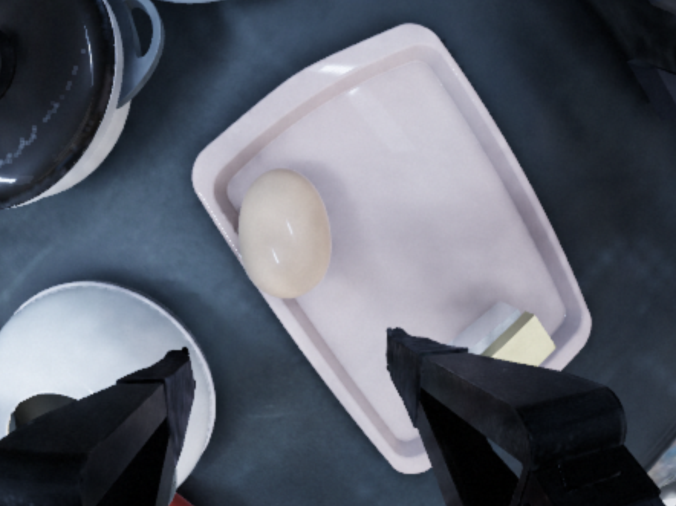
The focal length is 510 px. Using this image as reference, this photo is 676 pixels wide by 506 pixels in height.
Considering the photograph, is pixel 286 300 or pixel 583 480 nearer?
pixel 583 480

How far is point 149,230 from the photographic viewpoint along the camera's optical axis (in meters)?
0.241

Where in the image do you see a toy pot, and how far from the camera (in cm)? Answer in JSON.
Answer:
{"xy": [141, 66], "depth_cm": 18.5}

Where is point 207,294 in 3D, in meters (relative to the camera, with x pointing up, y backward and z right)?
(-0.021, -0.250, -0.066)

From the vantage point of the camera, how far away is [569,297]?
0.279 meters

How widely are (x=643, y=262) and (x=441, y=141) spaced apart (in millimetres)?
169

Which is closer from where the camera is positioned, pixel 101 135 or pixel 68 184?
pixel 101 135

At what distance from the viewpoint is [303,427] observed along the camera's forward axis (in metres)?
0.268

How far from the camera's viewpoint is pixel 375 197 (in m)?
0.257

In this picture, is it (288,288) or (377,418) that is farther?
(377,418)

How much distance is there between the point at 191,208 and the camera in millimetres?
244

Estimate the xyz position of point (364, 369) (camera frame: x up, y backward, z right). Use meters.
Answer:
(-0.062, -0.267, 0.015)

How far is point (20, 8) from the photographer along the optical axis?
15.4 centimetres

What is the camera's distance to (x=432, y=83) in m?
0.255

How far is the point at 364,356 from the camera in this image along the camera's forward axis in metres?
0.267

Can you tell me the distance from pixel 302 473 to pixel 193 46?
240mm

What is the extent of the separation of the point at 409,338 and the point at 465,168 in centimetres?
15.0

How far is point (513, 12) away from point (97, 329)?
0.906ft

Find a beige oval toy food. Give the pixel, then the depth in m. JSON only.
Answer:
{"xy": [294, 254], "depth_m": 0.209}
